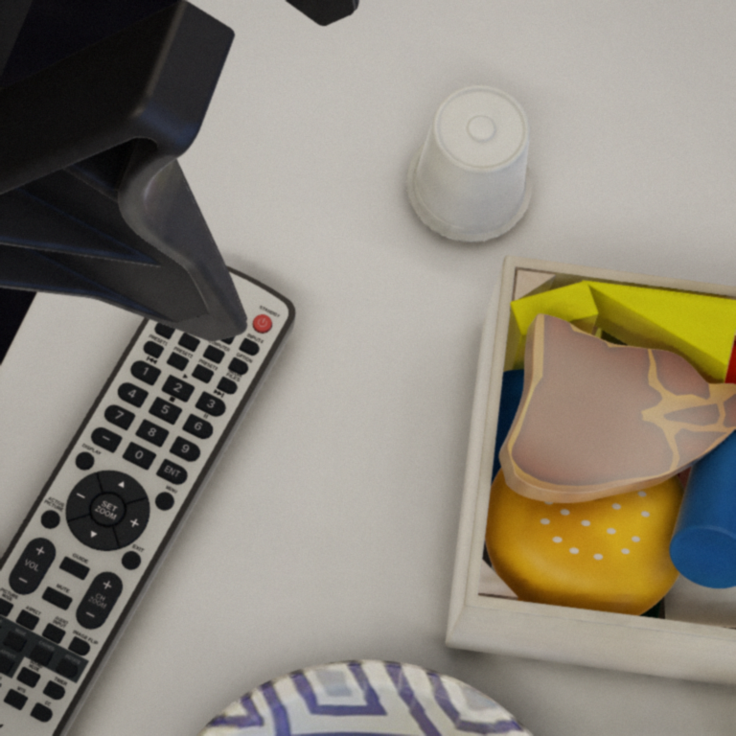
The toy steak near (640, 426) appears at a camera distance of 72.2 centimetres.
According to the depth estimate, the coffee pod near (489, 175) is 77.9 centimetres from the camera.
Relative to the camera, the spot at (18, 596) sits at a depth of 73.4 centimetres.
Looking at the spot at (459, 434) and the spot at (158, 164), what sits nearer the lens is the spot at (158, 164).
